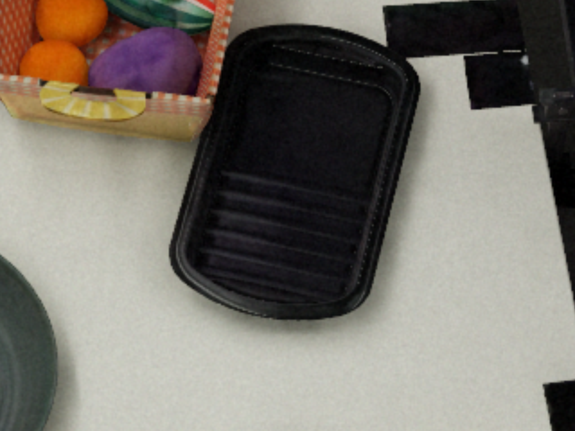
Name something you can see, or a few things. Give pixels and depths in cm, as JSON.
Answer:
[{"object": "black roasting tray", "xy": [338, 114], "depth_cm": 274.4}]

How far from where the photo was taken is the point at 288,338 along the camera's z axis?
2.649m

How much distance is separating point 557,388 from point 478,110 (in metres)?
0.246

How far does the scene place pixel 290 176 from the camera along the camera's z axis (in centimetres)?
271.5

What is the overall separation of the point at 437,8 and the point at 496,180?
0.162 meters

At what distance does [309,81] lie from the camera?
2758mm

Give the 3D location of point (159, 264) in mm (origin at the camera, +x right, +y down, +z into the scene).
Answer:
(-97, 37, 2676)

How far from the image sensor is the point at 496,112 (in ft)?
9.032

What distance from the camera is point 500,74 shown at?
2.770 meters

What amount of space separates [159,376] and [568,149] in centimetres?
108.9

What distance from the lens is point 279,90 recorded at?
275.3 centimetres

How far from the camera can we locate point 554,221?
270.6 cm

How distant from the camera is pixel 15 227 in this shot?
268.8 cm

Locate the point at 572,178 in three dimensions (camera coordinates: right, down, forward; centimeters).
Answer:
(22.4, -2.9, 279.4)
